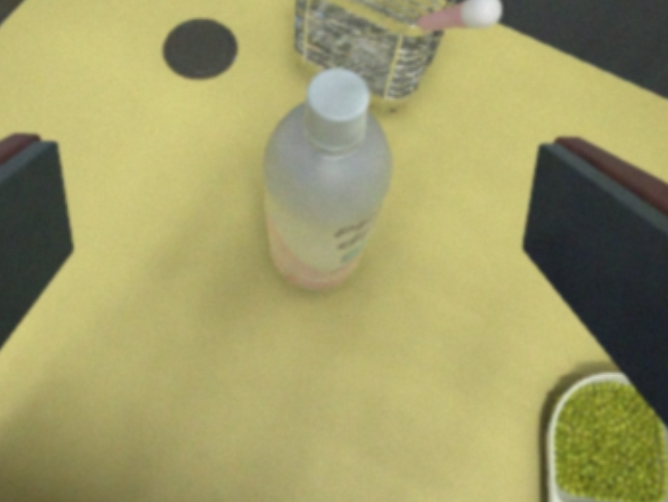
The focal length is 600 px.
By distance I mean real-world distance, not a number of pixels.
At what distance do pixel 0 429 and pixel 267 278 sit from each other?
187 millimetres

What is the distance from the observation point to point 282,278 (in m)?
0.413

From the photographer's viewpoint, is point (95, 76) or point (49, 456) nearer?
point (49, 456)

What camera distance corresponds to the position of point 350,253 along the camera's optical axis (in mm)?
341

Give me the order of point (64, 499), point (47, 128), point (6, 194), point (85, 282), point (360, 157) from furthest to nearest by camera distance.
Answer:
point (47, 128) → point (85, 282) → point (64, 499) → point (360, 157) → point (6, 194)

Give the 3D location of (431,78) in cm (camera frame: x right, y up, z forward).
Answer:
(7.9, 14.0, 47.5)

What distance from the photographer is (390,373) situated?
399mm

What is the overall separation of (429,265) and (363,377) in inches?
3.58

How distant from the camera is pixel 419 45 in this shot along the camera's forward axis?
0.465 meters

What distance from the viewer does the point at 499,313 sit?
0.417 metres

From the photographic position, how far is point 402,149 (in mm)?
452

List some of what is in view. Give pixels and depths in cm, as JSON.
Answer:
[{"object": "silver wire basket", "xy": [406, 62], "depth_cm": 47.1}, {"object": "utensil", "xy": [489, 6], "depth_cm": 31.6}, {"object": "bottle", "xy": [313, 199], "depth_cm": 27.0}]

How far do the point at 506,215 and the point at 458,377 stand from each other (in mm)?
125

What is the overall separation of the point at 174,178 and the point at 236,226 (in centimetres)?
6.0

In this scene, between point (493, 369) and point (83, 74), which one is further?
point (83, 74)

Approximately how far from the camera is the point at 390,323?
1.342 ft

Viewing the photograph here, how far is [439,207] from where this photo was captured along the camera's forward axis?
0.439 meters

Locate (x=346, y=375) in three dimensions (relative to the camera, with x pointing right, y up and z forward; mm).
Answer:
(8, -80, 396)
